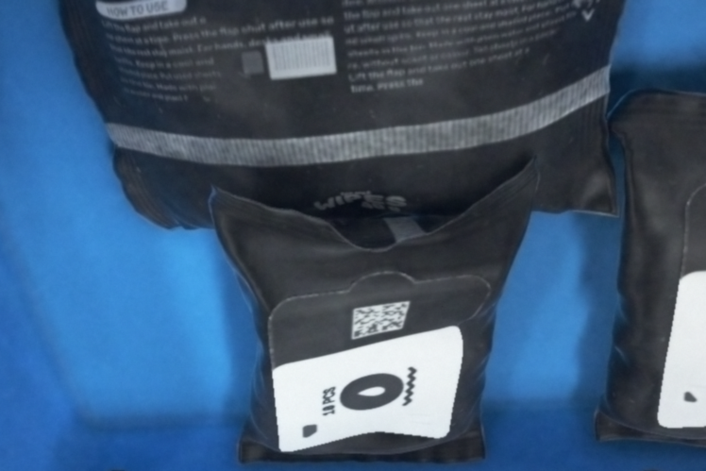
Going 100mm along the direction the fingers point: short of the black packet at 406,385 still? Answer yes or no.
No
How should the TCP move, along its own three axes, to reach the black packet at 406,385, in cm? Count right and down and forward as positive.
1.2, 1.1, 5.7
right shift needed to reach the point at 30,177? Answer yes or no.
No
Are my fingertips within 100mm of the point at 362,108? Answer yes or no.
Yes
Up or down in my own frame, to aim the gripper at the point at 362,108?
up
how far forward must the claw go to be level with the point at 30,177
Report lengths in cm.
7.1
